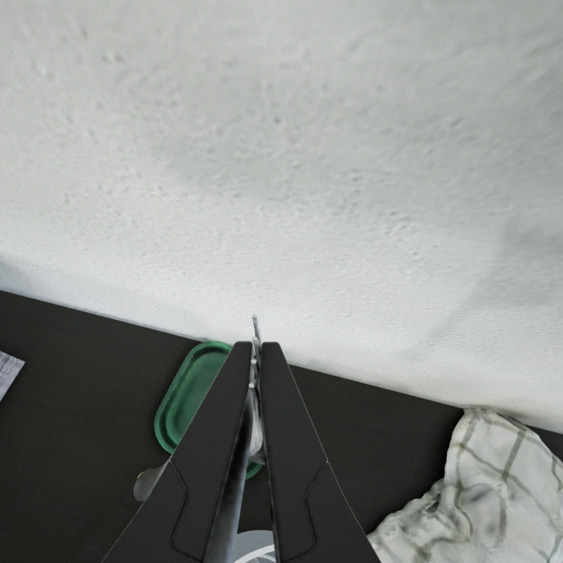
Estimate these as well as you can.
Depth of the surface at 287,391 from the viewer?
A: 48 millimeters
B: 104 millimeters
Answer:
B
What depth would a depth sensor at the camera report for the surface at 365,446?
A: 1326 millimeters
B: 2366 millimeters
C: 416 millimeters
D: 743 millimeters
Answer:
C
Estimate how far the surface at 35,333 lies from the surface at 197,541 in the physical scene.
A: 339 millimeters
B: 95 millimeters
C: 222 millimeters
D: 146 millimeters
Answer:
A
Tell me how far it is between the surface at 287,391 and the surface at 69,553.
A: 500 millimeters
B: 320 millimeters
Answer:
B
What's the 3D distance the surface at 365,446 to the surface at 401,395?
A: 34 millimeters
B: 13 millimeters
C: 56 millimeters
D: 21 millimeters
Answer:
C
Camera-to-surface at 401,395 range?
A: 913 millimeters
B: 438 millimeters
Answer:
B
